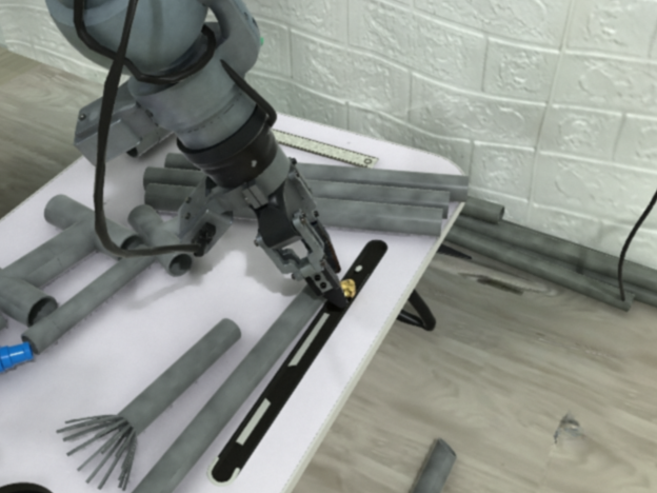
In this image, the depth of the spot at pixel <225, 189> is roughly 56.0 cm.
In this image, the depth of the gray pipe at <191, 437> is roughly 54.5 cm.
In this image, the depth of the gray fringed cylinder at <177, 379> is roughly 57.7 cm.
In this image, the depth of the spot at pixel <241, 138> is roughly 52.4 cm.
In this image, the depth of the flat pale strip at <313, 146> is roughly 84.8 cm.
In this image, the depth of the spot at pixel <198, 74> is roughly 48.5 cm.
